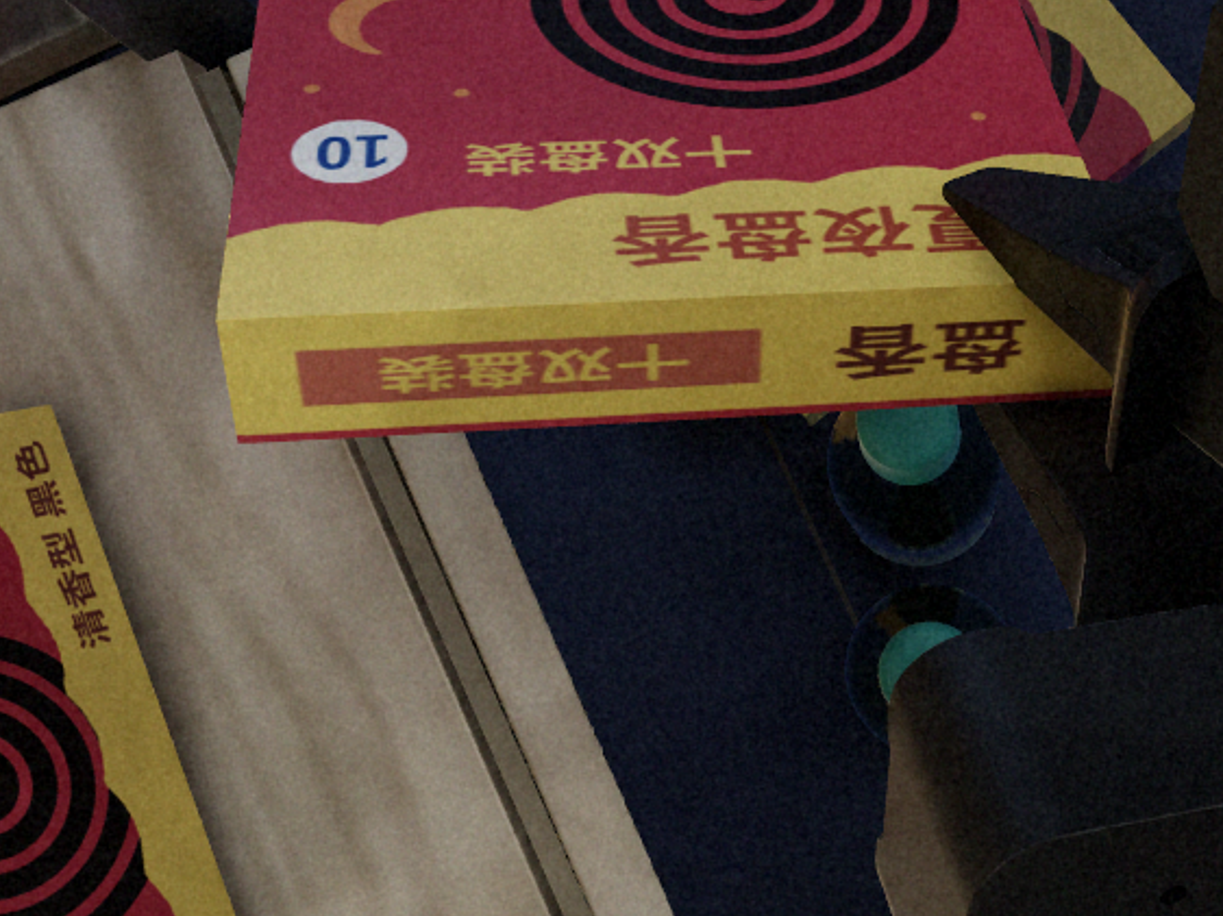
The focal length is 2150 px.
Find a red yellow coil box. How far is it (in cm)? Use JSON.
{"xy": [512, 207], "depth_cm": 32.1}
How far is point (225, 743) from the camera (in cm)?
49.9
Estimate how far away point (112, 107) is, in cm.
51.7
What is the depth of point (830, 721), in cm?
60.3
